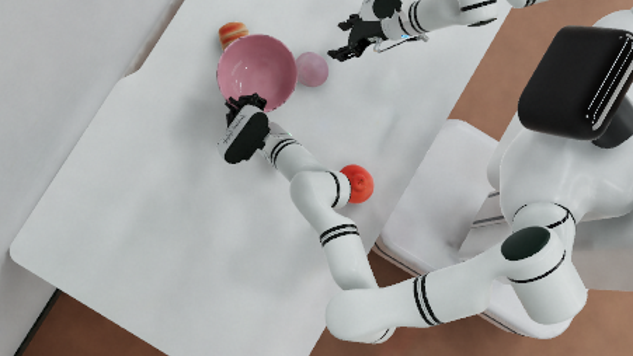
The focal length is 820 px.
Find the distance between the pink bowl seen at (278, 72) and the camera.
1.56 meters
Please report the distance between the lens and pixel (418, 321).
1.12 meters
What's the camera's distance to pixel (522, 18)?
2.50 meters
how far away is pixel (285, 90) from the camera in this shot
1.55 meters
